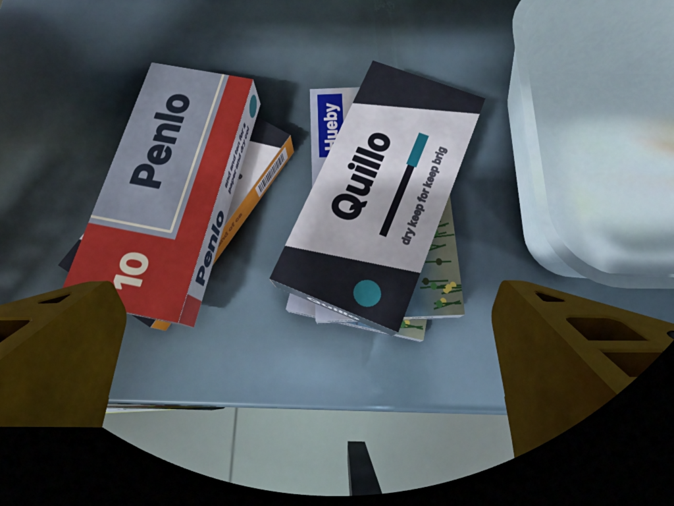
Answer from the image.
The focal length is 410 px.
| the pen box @ x=257, y=174 / the point at x=561, y=318 distance | 222 mm. |
| depth to the pen box @ x=257, y=174 | 270 mm. |
| nearest to cam (the point at x=22, y=414|the point at x=147, y=82) | The point at x=22, y=414. |
| depth reading for the point at x=61, y=257 | 279 mm. |
| camera range to the point at x=561, y=318 | 81 mm. |
| the point at x=594, y=240 camera range | 275 mm. |
| the point at x=327, y=118 observed depth | 270 mm. |
| depth reading for the point at x=492, y=168 | 294 mm. |
